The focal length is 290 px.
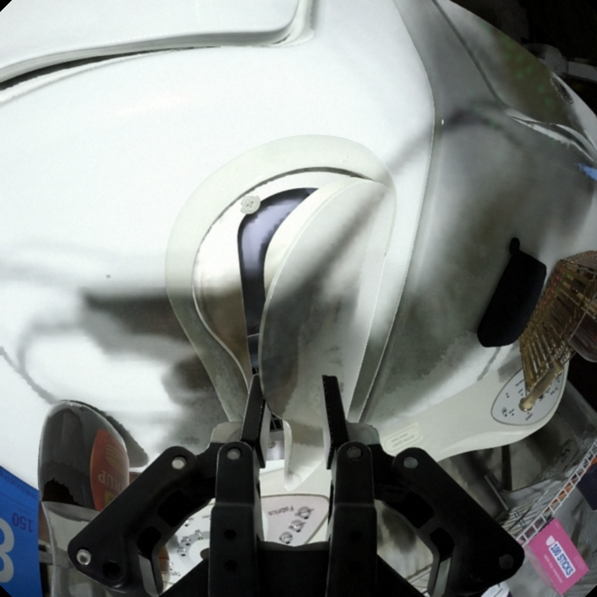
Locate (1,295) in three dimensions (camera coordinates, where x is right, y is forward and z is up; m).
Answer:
(-0.174, 0.102, 0.002)

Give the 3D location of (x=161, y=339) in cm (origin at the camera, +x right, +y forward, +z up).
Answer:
(-8.5, 16.1, -2.5)

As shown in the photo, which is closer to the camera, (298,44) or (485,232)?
(298,44)

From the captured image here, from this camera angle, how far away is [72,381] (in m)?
0.15

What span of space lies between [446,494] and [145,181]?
0.17 meters

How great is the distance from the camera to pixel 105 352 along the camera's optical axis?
151mm

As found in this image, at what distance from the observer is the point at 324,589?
0.144 ft

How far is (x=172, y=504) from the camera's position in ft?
0.26

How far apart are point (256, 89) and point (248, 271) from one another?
0.485 feet

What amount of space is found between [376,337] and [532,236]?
9.37 inches

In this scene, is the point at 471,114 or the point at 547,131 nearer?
the point at 471,114

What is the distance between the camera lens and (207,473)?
79mm

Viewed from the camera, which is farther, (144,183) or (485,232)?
(485,232)

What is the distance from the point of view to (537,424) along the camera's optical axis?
1.369ft

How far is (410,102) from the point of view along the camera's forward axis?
12.5 cm

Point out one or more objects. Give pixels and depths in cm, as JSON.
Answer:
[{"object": "dark pot holder", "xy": [521, 279], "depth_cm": 27.9}, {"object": "detergent dispenser lid", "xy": [307, 282], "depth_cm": 10.5}, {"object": "basket", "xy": [553, 370], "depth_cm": 24.7}]

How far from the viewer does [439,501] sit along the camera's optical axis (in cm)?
6.2

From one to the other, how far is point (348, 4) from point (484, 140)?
135 mm
